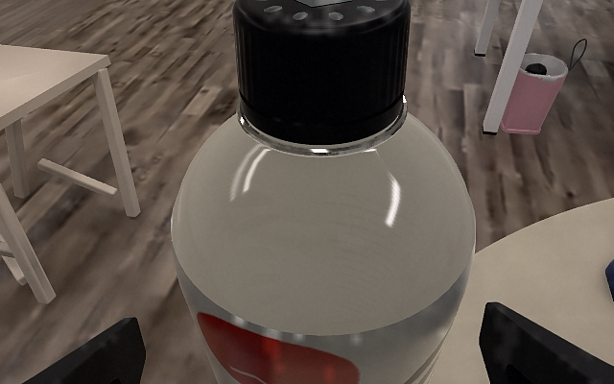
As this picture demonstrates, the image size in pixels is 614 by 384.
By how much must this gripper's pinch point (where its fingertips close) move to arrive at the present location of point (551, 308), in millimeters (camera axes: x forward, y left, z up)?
(169, -160, -41)

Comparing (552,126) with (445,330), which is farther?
(552,126)

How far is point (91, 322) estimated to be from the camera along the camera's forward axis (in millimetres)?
1092

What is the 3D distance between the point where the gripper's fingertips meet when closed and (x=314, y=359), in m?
0.032

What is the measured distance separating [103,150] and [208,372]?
1014 mm

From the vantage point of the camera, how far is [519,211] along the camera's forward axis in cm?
134.3

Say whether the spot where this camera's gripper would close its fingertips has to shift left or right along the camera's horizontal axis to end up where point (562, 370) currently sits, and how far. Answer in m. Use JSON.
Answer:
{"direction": "right", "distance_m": 0.045}

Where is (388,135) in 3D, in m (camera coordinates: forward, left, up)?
(0.075, -0.014, 0.010)

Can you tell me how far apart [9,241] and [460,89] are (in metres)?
1.740

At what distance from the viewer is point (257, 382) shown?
3.64 inches

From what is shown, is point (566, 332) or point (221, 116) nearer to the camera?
point (566, 332)

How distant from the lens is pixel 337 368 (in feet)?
0.267

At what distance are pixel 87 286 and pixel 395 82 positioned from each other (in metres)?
1.293

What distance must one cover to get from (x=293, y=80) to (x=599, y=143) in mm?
1881

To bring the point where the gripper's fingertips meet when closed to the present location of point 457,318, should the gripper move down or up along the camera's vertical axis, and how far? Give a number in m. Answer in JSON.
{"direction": "down", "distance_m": 0.046}

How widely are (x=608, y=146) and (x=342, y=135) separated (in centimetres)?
187.5

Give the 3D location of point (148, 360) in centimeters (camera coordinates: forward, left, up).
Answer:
(101.5, 37.9, -40.2)

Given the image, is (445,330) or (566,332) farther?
(566,332)

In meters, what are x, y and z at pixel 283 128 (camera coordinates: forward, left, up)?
(0.071, 0.004, 0.011)

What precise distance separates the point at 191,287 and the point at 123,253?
4.217 feet

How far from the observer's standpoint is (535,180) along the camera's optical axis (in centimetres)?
144.9

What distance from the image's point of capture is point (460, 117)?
1728 millimetres

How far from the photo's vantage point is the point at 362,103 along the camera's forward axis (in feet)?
0.223

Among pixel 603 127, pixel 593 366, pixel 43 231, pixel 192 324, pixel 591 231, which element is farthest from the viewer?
pixel 603 127

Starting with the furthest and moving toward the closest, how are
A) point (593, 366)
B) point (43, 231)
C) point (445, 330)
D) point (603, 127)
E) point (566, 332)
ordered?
point (603, 127) > point (43, 231) > point (566, 332) > point (445, 330) > point (593, 366)

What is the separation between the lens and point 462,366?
0.253 meters

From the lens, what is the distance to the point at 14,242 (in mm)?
1019
